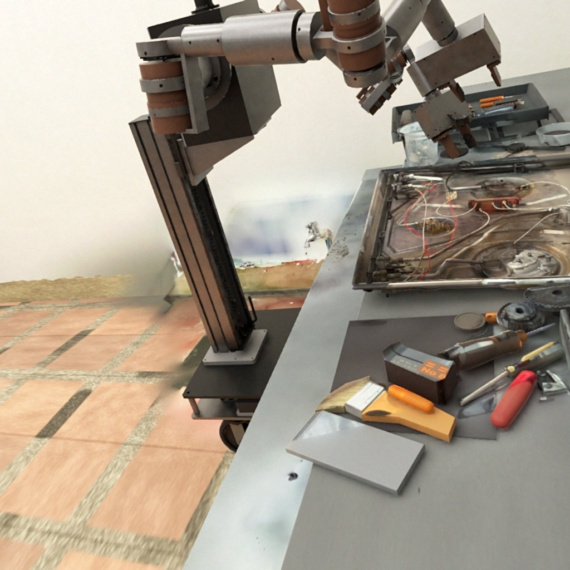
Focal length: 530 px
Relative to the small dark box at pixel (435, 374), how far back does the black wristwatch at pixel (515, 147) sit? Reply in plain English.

The black wristwatch at pixel (515, 147) sits 745 mm further back.

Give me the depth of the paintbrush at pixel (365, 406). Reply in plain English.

Somewhere near 718 mm.

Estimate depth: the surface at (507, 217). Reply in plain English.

Looks like 1070 mm.

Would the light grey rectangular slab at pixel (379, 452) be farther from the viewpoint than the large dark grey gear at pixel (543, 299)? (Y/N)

N.

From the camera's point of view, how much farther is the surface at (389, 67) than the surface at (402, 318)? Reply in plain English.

It's 457 mm farther away.

